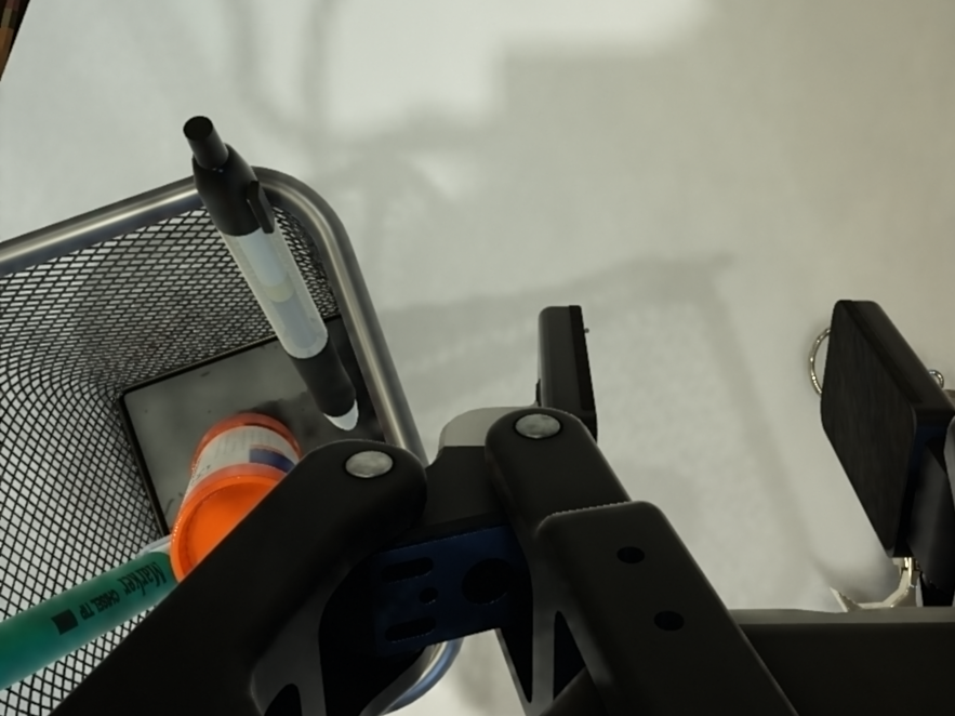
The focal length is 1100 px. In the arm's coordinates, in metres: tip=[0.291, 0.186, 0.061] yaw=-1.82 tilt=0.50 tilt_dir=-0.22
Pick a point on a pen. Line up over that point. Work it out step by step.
Pen: pixel (233, 200)
Where the gripper would land: (626, 374)
Gap right in the picture ≈ -0.077 m
Gap up in the picture ≈ 0.027 m
Picture right, in the arm's axes = (cos(yaw), sin(yaw)) = (cos(-1.82), sin(-1.82)) = (-0.247, -0.969)
Picture up, in the arm's axes = (-sin(yaw), cos(yaw)) = (0.969, -0.247)
Move = gap right × picture right + gap up × picture up = -0.077 × (-0.247, -0.969) + 0.027 × (0.969, -0.247) = (0.045, 0.068) m
Target = tip + move = (0.291, 0.186) + (0.045, 0.068) = (0.336, 0.254) m
Distance to move = √(0.045² + 0.068²) = 0.082 m
Lined up before moving (within 0.02 m)? 0.082 ≥ 0.02, so no
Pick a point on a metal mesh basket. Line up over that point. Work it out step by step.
Metal mesh basket: pixel (200, 399)
Where the gripper would land: (626, 374)
Gap right in the picture ≈ -0.117 m
Gap up in the picture ≈ -0.007 m
Picture right, in the arm's axes = (cos(yaw), sin(yaw)) = (cos(-1.82), sin(-1.82)) = (-0.247, -0.969)
Picture up, in the arm's axes = (-sin(yaw), cos(yaw)) = (0.969, -0.247)
Move = gap right × picture right + gap up × picture up = -0.117 × (-0.247, -0.969) + (-0.007) × (0.969, -0.247) = (0.022, 0.115) m
Target = tip + move = (0.291, 0.186) + (0.022, 0.115) = (0.313, 0.301) m
Distance to move = √(0.022² + 0.115²) = 0.117 m
Lined up before moving (within 0.02 m)? 0.117 ≥ 0.02, so no
